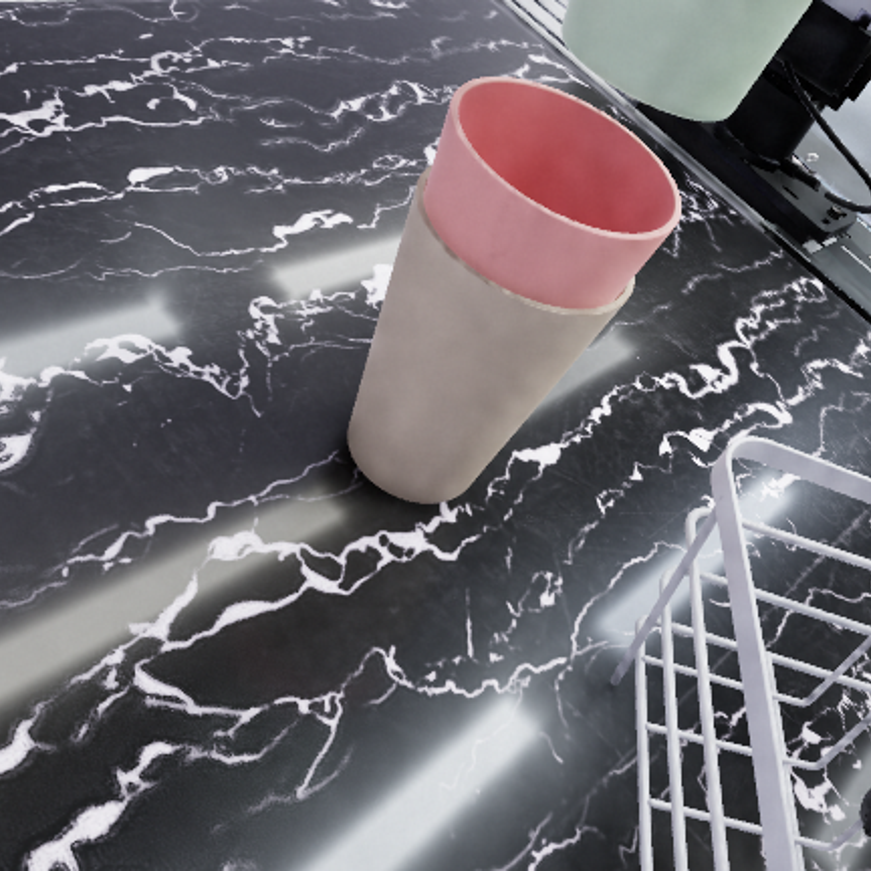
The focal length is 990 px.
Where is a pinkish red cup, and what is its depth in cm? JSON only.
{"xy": [547, 188], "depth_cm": 39.0}
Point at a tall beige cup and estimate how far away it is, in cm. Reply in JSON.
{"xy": [470, 390], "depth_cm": 36.6}
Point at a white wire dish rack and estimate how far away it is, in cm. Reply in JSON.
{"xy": [779, 779], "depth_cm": 25.6}
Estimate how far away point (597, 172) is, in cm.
38.0
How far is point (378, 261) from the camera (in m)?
0.53
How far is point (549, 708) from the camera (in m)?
0.39
